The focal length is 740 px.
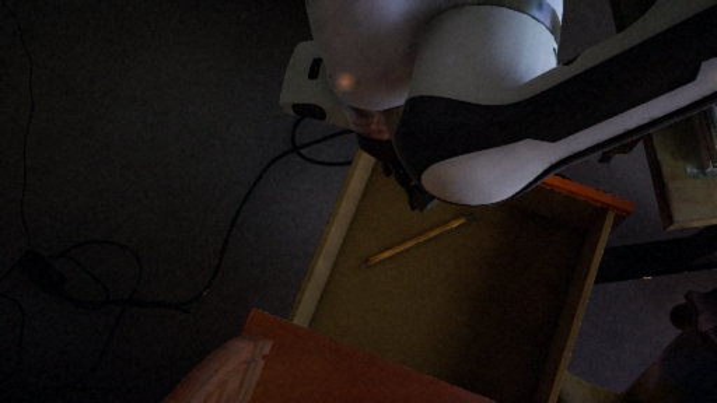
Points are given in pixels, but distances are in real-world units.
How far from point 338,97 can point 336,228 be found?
0.390 metres

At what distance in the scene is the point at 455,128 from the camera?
0.444m

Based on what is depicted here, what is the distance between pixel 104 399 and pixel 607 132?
1.439 m

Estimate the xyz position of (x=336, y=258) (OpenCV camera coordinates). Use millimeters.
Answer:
(-30, 79, 1028)

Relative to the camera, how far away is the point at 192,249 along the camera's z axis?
167.6 centimetres

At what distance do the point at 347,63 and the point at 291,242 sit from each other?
3.827 ft

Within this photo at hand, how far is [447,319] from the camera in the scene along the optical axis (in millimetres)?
995

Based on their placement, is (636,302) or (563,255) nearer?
(563,255)

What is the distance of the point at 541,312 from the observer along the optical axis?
3.245ft

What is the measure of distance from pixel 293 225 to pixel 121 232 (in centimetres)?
39.7

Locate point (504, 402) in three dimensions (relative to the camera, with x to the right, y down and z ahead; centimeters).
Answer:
(18.9, 26.0, 96.0)

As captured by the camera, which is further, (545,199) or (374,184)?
(374,184)

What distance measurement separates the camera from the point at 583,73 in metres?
0.398

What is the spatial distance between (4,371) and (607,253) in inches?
51.74

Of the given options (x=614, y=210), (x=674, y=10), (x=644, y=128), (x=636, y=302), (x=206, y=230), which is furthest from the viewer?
(x=206, y=230)

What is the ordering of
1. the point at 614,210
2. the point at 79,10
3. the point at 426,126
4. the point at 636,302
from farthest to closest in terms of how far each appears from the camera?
the point at 79,10
the point at 636,302
the point at 614,210
the point at 426,126

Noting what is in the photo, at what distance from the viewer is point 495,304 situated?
996 millimetres

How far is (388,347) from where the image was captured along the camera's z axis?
989mm

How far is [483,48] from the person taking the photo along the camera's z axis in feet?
1.525

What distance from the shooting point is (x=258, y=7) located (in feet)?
6.031

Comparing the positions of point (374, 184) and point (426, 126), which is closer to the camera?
point (426, 126)

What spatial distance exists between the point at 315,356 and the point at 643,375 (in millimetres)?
462

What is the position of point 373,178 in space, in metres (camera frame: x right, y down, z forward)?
(0.021, -0.033, 1.058)
